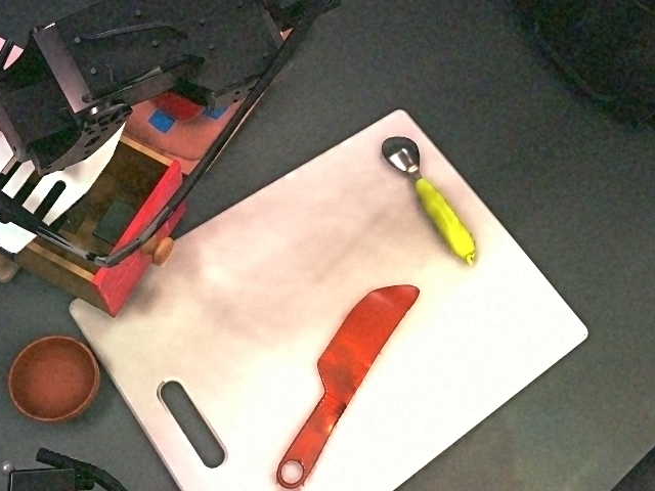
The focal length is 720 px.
depth of the surface at (402, 120)
No need to be exact. Say it as you would aloud.

Seventy centimetres

The orange red bowl at (51, 363) closer than 30 centimetres to the lens? (yes/no)

No

i need the depth for the surface at (251, 360)
No need to be exact. Say it as you would aloud.

Fifty-nine centimetres

how far away is the surface at (108, 234) from the camera in this shot
No need to be exact. Say it as you would aloud.

Fifty-seven centimetres

Which one is deeper in the image, the surface at (517, 73) or the surface at (625, 438)?

The surface at (517, 73)

From the camera's viewpoint, is the surface at (81, 410) closer in than the surface at (644, 39)? (yes/no)

Yes

